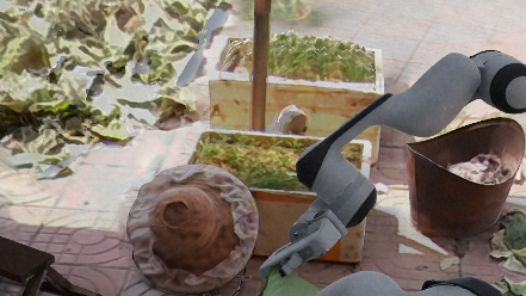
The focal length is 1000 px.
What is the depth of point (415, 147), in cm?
306.0
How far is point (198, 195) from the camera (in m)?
2.637
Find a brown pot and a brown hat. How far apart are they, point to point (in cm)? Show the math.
Brown pot: pixel (487, 154), depth ≈ 324.7 cm
Brown hat: pixel (193, 254), depth ≈ 265.0 cm
Gap across the image ≈ 90.4 cm
Depth gap = 324.7 - 265.0 = 59.7 cm
Total distance = √(gap across the image² + depth gap²) = √(90.4² + 59.7²) = 108.3 cm
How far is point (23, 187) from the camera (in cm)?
313.5
